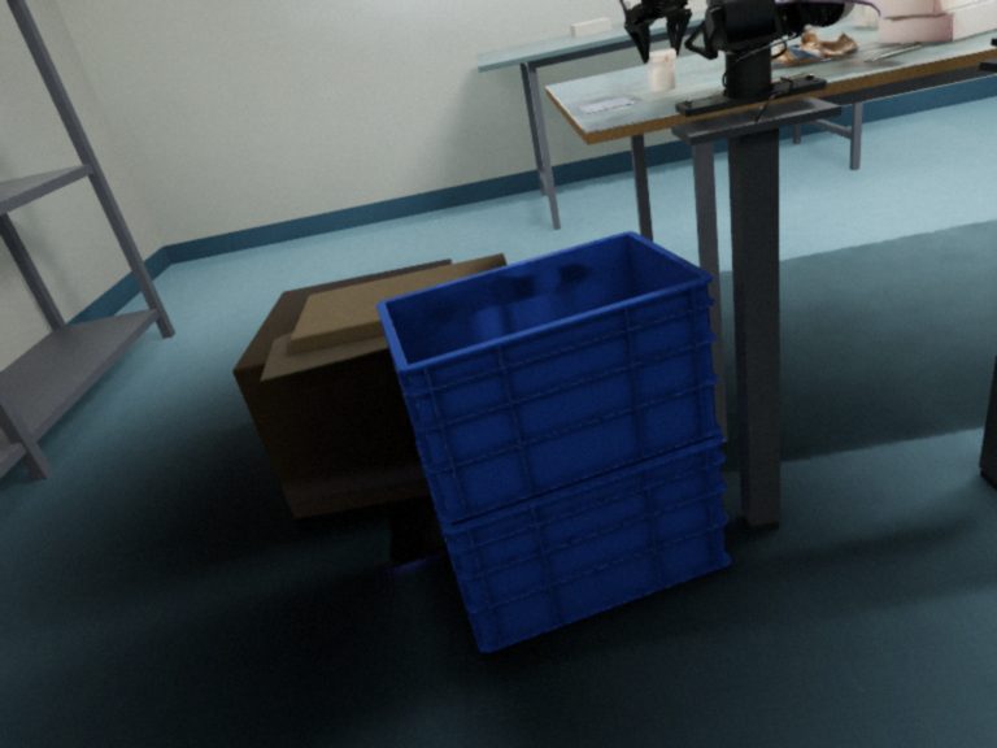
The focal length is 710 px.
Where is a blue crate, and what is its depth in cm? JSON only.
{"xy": [609, 391], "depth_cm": 109.6}
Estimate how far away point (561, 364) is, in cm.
105.3
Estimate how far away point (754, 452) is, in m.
1.271
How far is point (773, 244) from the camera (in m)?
1.088
